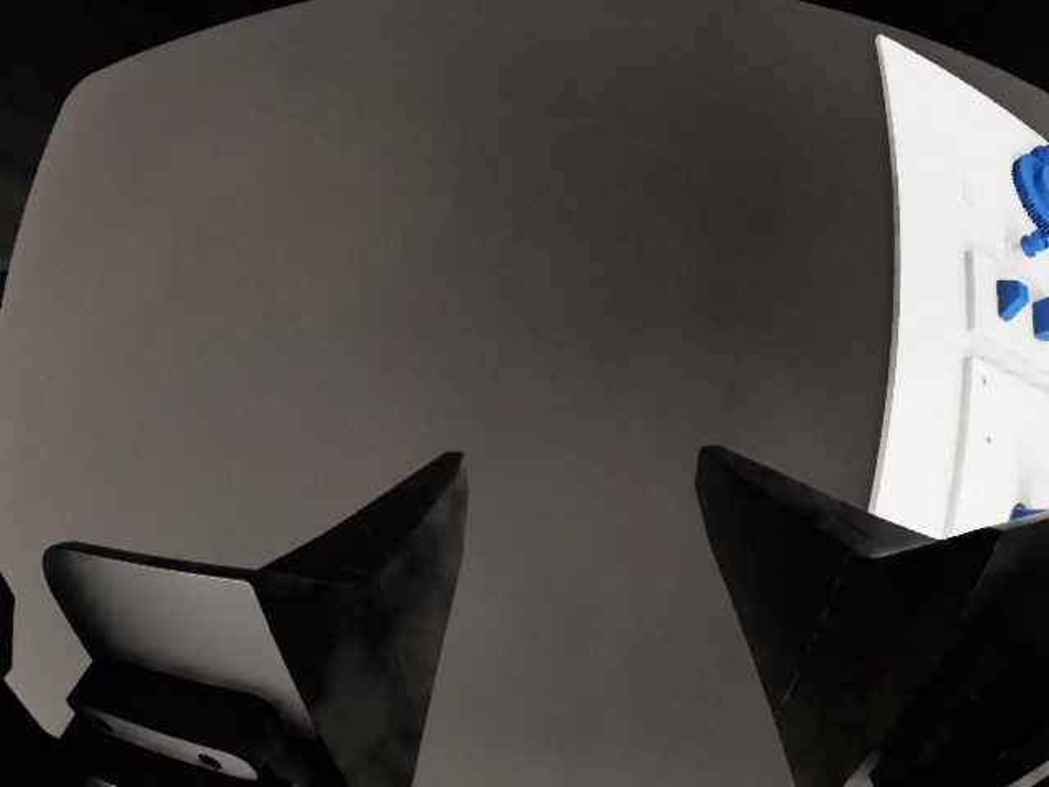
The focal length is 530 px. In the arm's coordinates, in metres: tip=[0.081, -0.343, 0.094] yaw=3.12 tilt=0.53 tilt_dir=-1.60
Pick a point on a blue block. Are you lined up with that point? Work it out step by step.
Blue block: pixel (1015, 292)
Where the gripper would land: (558, 473)
Gap right in the image: about 0.248 m
Gap up in the image: about 0.078 m
Image right, in the arm's axes = (cos(yaw), sin(yaw)) = (cos(3.12), sin(3.12)) = (-1.000, 0.022)
Image up, in the arm's axes = (-sin(yaw), cos(yaw)) = (-0.022, -1.000)
Move = gap right * image right + gap up * image up = 0.248 * (-1.000, 0.022) + 0.078 * (-0.022, -1.000) = (-0.250, -0.073) m
New position = tip + move = (0.081, -0.343) + (-0.250, -0.073) = (-0.169, -0.416) m
Distance to move = sqrt((-0.250)^2 + (-0.073)^2) = 0.260 m
Lined up (within 0.02 m)? 0.260 >= 0.02, so no
